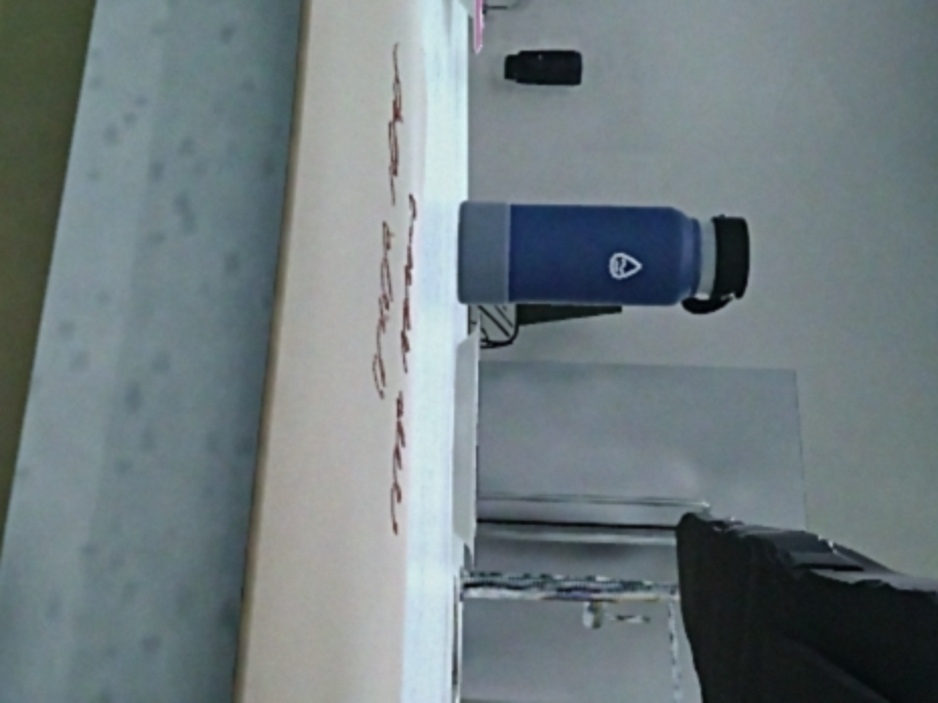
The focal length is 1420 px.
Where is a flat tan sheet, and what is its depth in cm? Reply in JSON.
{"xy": [351, 266], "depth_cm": 20.4}
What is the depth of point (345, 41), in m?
0.198
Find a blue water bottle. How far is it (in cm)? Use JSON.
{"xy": [505, 233], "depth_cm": 119.5}
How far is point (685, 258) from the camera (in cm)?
118.6
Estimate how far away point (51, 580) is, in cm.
16.5
